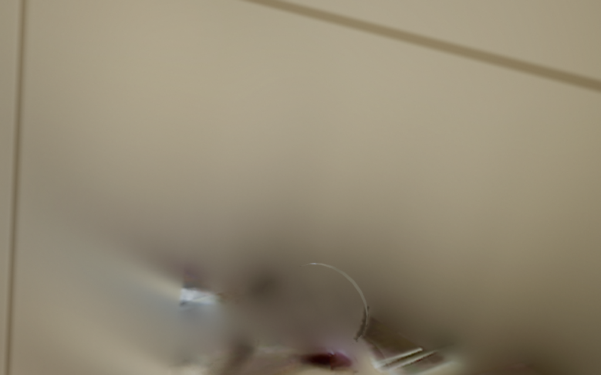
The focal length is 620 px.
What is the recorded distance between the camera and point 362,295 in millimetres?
341

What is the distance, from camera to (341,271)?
1.125ft

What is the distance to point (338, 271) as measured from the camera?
0.342 meters

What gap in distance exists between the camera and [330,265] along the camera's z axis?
1.134ft

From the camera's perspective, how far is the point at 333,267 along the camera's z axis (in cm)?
34.4

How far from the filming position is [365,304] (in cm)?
34.1
